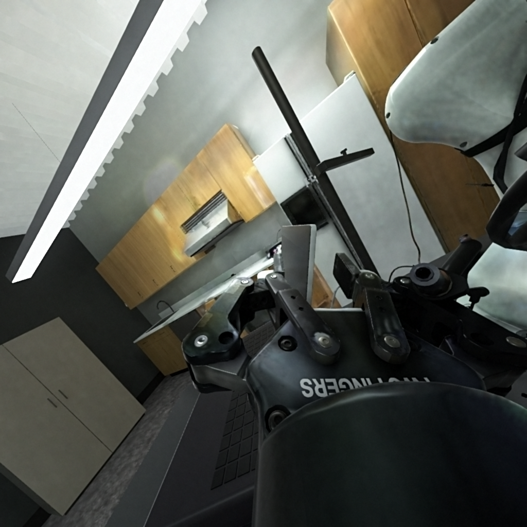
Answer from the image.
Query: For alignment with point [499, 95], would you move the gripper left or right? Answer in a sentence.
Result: The answer is right.
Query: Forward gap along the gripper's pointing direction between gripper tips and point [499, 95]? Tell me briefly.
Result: 12.2 cm from the fingertips.
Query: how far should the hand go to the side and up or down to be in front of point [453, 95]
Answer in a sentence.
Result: You'd go 18.1 cm right and 15.1 cm up.
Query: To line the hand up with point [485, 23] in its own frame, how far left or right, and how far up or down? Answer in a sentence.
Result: It's 18.3 cm right and 20.6 cm up.
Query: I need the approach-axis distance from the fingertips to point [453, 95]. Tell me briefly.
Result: About 14.1 cm along the axis.
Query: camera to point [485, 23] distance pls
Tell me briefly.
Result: Somewhere near 19.2 cm.
